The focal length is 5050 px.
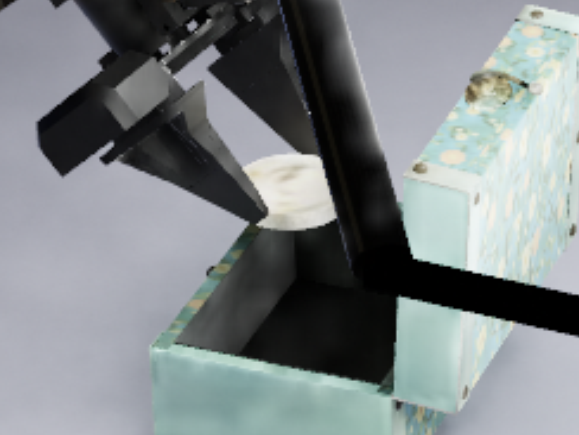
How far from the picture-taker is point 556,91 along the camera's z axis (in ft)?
7.629

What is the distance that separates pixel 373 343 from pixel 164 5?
214mm

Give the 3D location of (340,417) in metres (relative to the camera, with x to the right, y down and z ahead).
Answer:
(0.023, 0.092, 2.321)

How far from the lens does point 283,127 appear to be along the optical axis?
7.874ft

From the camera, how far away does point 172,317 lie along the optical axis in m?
2.469

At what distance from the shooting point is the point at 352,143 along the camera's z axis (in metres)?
1.756

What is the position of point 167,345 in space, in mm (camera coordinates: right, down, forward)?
(-57, 60, 2346)

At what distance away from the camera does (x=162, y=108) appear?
7.590ft

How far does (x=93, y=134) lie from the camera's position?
2298 millimetres

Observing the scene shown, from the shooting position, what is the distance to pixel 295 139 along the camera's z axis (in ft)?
7.867

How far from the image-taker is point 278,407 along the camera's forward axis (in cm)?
233.2

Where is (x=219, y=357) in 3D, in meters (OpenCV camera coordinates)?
(-0.032, 0.065, 2.336)

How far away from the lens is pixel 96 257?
8.262 feet
